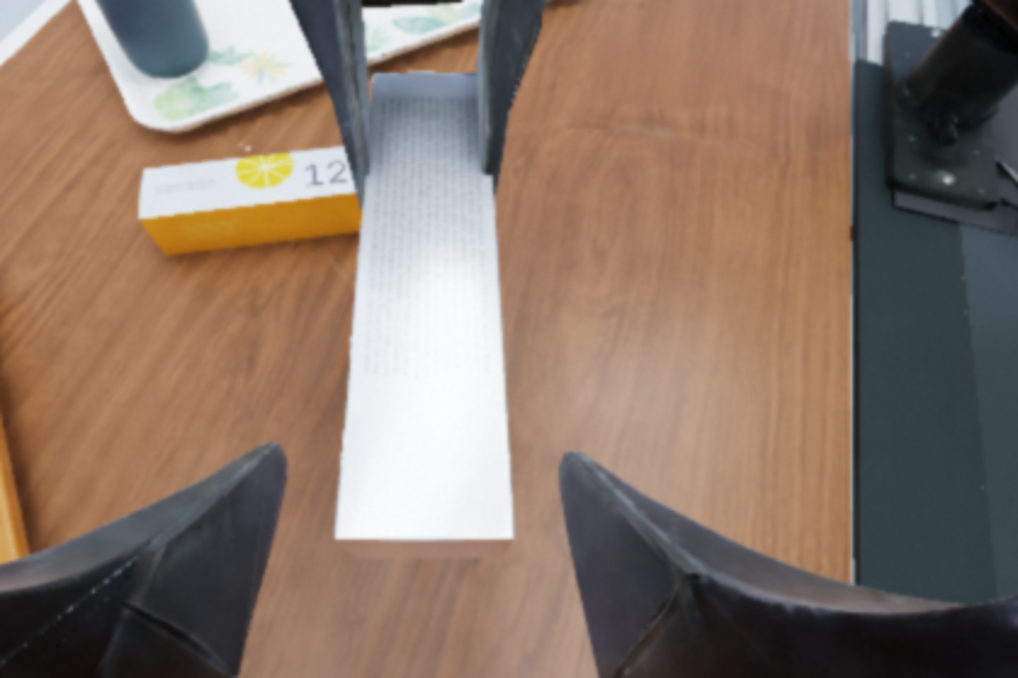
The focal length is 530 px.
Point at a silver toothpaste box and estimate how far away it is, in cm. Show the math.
Position in the image: (445, 249)
Opposite edges: (352, 315), (500, 315)
Apparent span = 500 - 352 = 148 px
Actual span: about 4.2 cm
Distance from the camera = focal length * actual span / apparent span = 530 * 4.2 / 148 = 15.0 cm
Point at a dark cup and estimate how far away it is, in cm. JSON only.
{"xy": [166, 40], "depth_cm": 41.5}
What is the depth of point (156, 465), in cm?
30.9
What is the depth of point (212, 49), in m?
0.47
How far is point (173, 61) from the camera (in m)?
0.43
